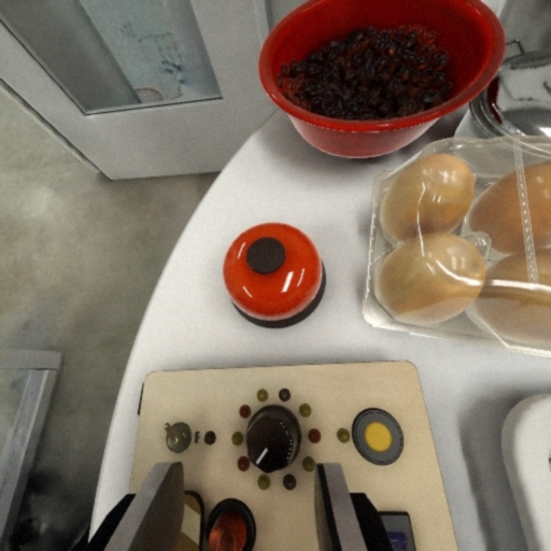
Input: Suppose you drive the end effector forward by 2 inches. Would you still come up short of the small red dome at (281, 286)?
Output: yes
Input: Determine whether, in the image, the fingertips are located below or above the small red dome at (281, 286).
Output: below
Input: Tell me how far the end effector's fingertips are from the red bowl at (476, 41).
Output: 11.2 inches
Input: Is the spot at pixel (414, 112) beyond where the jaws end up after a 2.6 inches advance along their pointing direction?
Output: yes
